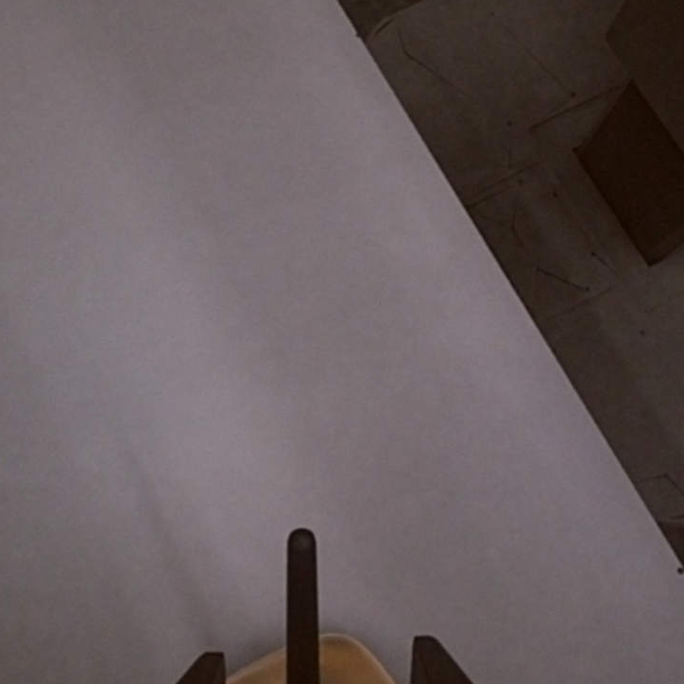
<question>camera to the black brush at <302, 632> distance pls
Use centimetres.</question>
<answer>10.9 cm</answer>
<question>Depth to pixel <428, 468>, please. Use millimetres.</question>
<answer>218 mm</answer>
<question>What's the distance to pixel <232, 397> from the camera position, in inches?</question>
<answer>8.7 in</answer>
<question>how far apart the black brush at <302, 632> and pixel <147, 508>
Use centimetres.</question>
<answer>11.7 cm</answer>
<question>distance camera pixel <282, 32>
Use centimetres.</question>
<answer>25.3 cm</answer>
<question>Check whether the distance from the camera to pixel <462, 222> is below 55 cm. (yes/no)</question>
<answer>yes</answer>
